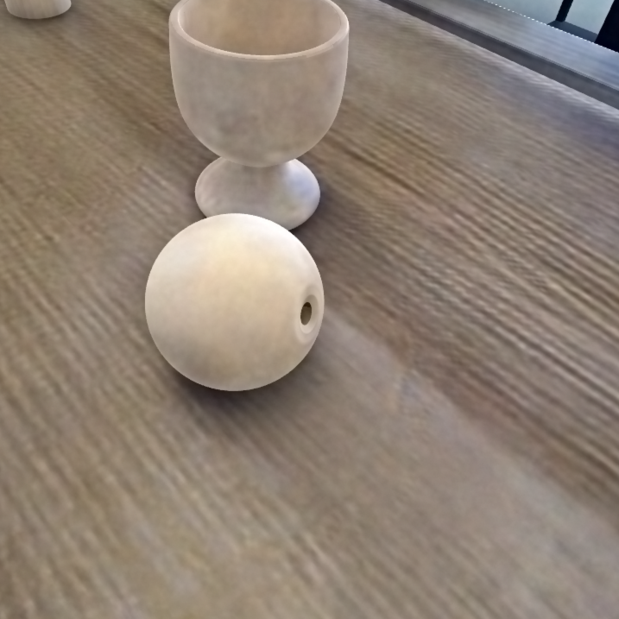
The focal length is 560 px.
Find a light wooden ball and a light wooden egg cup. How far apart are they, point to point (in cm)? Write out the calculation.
Light wooden ball: at (269, 296), depth ≈ 11.4 cm
Light wooden egg cup: at (267, 73), depth ≈ 13.4 cm
Gap across the image ≈ 5.5 cm
Depth gap = 13.4 - 11.4 = 2.0 cm
Distance = √(gap across the image² + depth gap²) = √(5.5² + 2.0²) = 5.9 cm
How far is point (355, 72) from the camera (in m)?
0.249
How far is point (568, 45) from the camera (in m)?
0.260
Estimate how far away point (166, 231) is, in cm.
17.9
